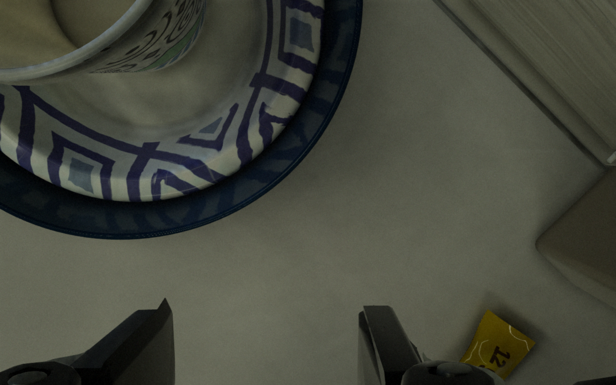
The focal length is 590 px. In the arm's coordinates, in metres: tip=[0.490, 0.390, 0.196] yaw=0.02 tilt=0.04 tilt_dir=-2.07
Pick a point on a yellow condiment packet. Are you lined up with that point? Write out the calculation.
Yellow condiment packet: pixel (494, 351)
Where the gripper would land: (297, 223)
Offset right in the image ≈ 0.095 m
Offset up in the image ≈ -0.059 m
Image right, in the arm's axes = (cos(yaw), sin(yaw)) = (cos(0.02), sin(0.02)) = (1.000, 0.020)
Image up, in the arm's axes = (-sin(yaw), cos(yaw)) = (-0.020, 1.000)
Move = offset right × image right + offset up × image up = 0.095 × (1.000, 0.020) + (-0.059) × (-0.020, 1.000) = (0.096, -0.057) m
Goal = tip + move = (0.490, 0.390) + (0.096, -0.057) = (0.586, 0.333) m
Length of the move = √(0.096² + (-0.057)²) = 0.112 m
Lined up (within 0.02 m)? 0.112 ≥ 0.02, so no
